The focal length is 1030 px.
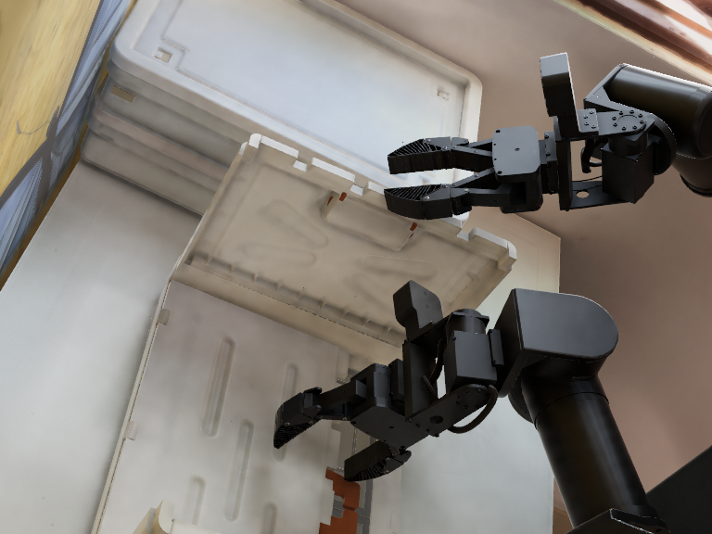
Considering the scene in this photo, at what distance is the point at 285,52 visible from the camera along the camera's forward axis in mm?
1399

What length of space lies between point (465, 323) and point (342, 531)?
288 mm

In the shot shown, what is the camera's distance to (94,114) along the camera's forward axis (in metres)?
1.287

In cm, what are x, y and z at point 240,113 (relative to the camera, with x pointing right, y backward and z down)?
(-14.0, -125.0, -18.6)

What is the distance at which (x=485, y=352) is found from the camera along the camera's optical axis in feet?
3.277

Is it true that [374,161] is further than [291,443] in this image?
Yes

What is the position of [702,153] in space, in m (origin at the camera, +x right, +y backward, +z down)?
(0.367, -1.093, -0.120)

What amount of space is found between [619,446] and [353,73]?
70.7 centimetres

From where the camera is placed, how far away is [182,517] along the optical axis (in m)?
1.048

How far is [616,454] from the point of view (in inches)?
36.57

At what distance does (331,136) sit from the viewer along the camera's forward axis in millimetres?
1329

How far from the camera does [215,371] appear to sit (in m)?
1.185

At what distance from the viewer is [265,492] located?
3.654 ft

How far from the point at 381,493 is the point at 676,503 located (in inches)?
14.05

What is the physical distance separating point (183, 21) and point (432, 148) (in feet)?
1.348

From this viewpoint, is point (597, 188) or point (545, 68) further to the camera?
point (597, 188)

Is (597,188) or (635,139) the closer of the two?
(635,139)
